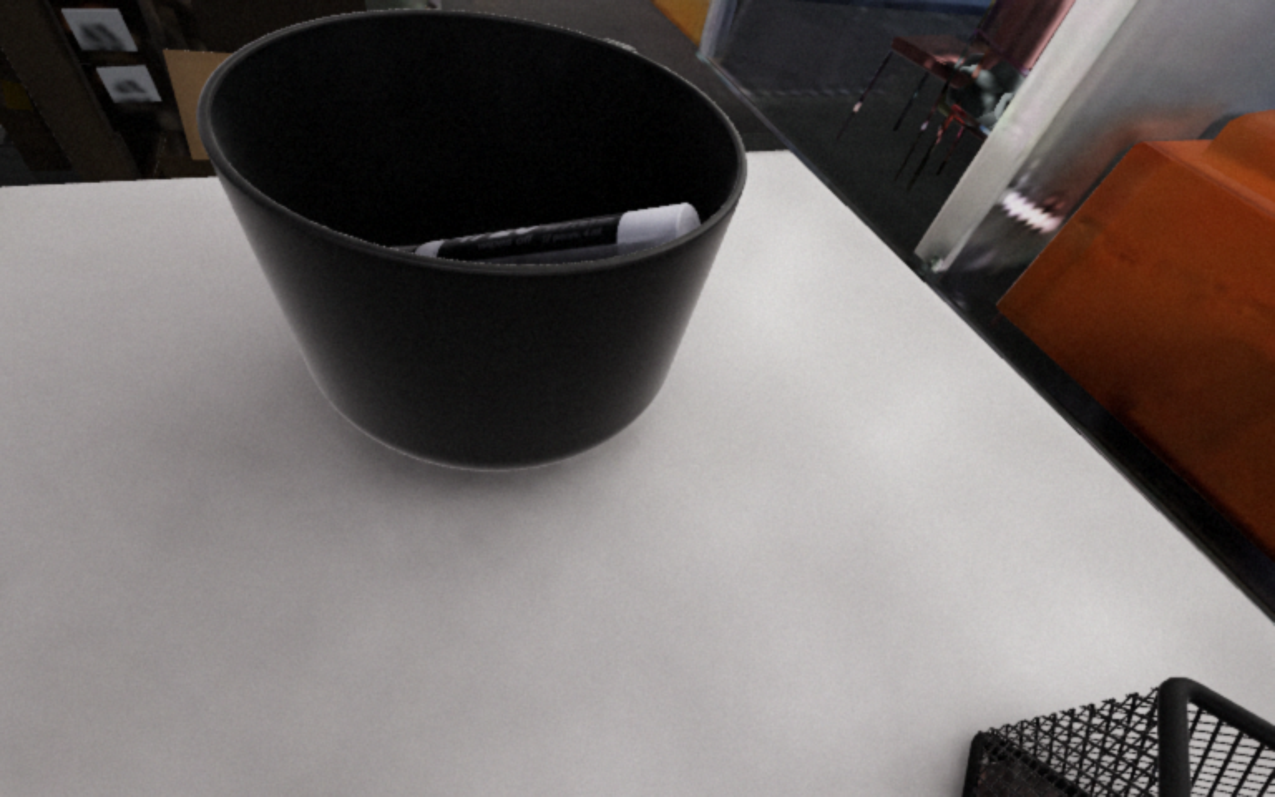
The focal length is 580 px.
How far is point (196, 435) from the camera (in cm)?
17.0
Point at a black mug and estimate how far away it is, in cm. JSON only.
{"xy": [407, 165], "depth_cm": 20.2}
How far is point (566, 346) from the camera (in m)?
0.126
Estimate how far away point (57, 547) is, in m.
0.144
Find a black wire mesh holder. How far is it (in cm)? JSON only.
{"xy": [1171, 771], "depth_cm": 9.7}
